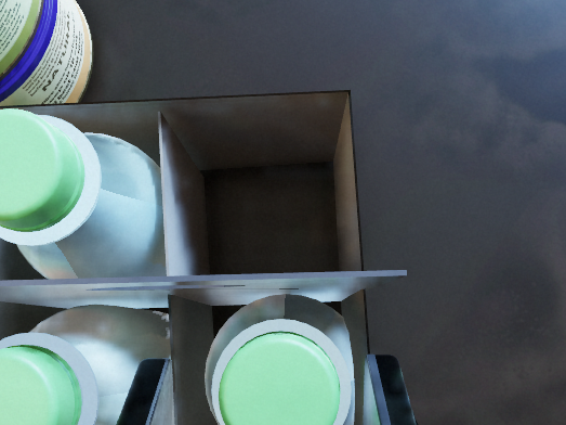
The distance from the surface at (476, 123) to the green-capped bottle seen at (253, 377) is 0.209 meters.
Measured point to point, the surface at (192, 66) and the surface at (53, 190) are 0.183 meters apart.
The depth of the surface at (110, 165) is 0.219 meters.
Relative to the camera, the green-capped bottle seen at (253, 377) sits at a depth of 0.167 meters.
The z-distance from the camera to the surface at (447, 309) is 0.331 meters.
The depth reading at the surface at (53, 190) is 0.175 meters.
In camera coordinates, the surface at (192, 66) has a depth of 0.348 meters.
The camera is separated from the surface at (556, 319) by 0.329 meters.
